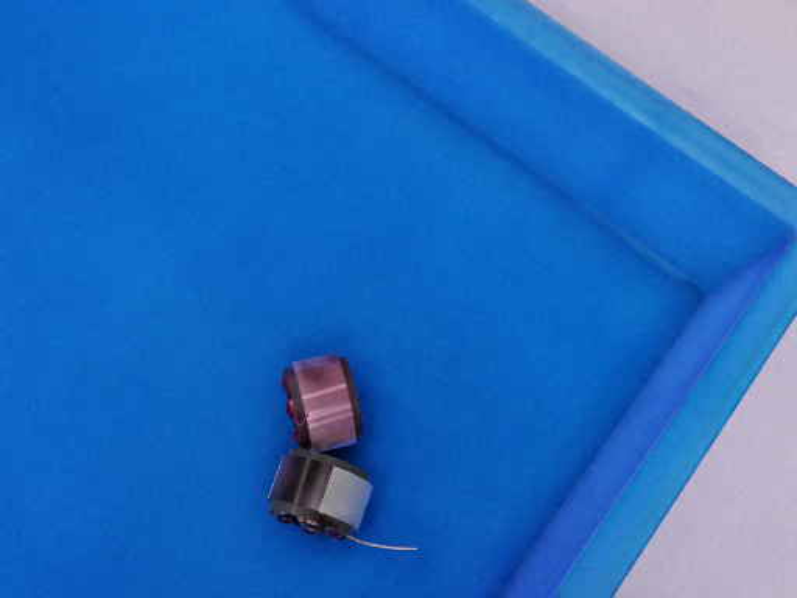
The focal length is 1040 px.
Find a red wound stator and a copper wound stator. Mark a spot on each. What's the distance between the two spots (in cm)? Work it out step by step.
Red wound stator: at (324, 382), depth: about 38.6 cm
Copper wound stator: at (323, 506), depth: about 37.2 cm
Difference in the image plane: about 4.3 cm
Depth difference = 38.6 - 37.2 = 1.4 cm
Straight-line distance = sqrt(difference in the image plane^2 + depth difference^2) = sqrt(4.3^2 + 1.4^2) = 4.5 cm
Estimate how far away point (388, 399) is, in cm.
42.4
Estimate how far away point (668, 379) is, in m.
0.405
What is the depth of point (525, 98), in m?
0.428
